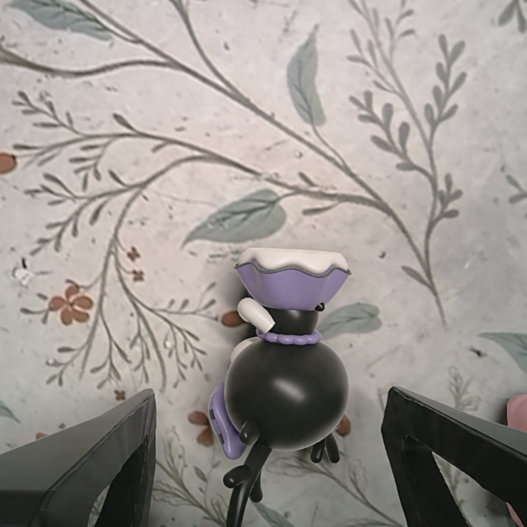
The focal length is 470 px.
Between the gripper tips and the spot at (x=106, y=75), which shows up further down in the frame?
the gripper tips
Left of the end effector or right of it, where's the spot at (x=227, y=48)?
left
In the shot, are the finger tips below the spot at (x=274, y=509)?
no
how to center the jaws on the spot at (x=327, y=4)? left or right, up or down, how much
right: 0.016 m, up: 0.110 m
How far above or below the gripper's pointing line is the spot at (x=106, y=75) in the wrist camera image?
up: 0.091 m
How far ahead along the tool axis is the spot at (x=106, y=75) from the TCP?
0.029 m
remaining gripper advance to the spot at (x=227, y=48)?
0.031 m
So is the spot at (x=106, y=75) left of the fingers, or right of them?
left
